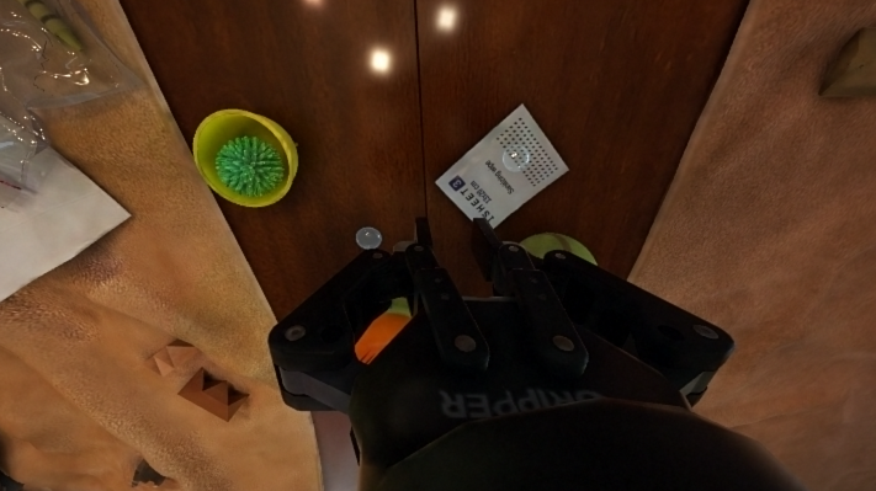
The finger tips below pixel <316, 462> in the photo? Nope.
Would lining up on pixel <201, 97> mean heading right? Nope
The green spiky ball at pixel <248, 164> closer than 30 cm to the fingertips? Yep
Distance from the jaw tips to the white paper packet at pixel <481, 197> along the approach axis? That'd be 5.0 cm.
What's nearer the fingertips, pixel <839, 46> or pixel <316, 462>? Pixel <839, 46> is nearer.
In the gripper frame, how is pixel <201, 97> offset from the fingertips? Go 16.3 cm to the left, 7.5 cm up and 5.2 cm forward.
